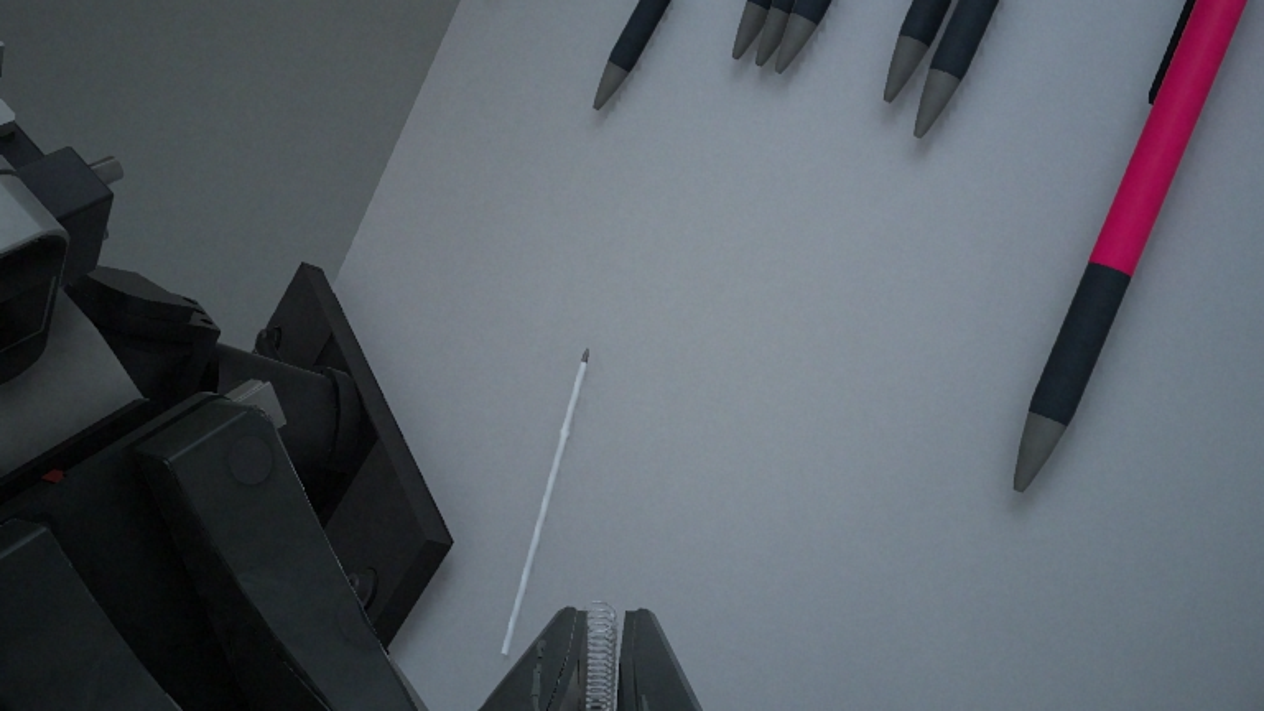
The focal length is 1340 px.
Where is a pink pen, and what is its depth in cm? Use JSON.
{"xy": [1212, 27], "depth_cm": 29.1}
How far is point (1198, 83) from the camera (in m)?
0.29
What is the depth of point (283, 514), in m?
0.23
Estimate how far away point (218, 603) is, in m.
0.23
